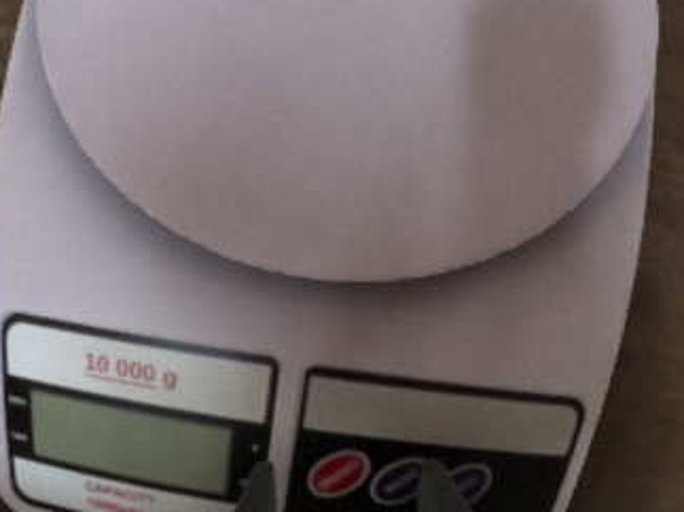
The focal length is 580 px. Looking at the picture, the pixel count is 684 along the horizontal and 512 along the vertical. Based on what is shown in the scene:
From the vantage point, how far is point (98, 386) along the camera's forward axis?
0.126m

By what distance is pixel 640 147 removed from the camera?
0.123 m

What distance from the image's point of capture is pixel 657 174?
150 millimetres

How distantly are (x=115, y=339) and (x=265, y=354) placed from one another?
3.5cm

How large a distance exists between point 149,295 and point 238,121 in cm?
4.3

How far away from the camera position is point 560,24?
0.112 meters

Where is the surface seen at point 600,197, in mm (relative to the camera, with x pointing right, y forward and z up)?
(59, 123, 14)

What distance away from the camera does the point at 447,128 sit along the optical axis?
0.112 m

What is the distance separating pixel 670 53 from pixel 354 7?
0.103 m

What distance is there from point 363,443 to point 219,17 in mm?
98

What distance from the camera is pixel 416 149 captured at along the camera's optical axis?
11.2 centimetres

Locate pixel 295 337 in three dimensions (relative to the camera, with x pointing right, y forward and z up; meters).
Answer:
(-0.010, 0.125, -0.018)

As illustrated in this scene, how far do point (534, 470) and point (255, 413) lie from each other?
0.230ft

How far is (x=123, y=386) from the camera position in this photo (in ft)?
0.415

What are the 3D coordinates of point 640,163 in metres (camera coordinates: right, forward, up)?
(0.070, 0.123, 0.022)

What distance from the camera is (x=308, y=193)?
11.1 cm

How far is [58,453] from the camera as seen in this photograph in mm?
130
